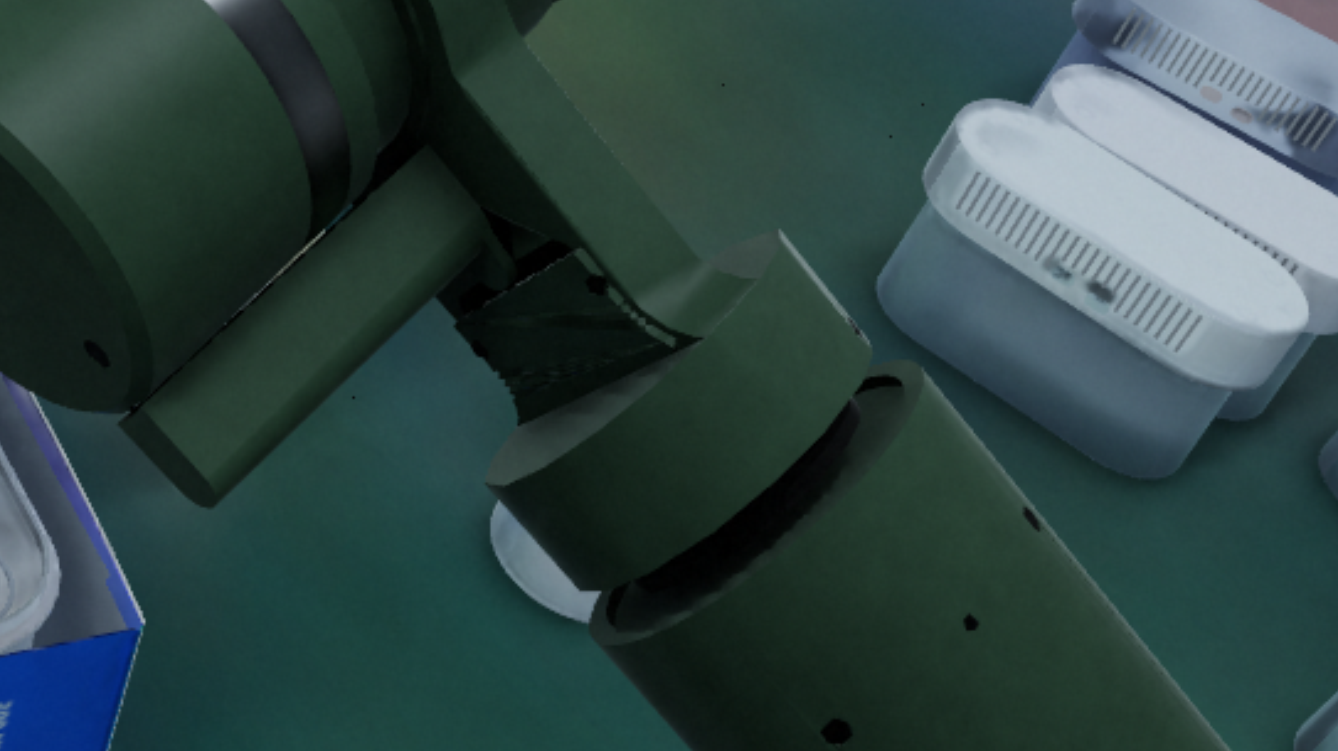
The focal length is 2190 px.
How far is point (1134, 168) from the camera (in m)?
0.934
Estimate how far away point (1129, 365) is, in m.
0.906
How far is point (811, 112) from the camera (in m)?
1.054
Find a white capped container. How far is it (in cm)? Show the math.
Location: (1065, 343)
Edges: (892, 253), (1192, 445)
Apparent size = sqrt((1192 - 892)^2 + (445 - 253)^2) = 356 px
Actual size: about 15.1 cm
Depth = focal length * actual size / apparent size = 2190 * 15.1 / 356 = 92.9 cm
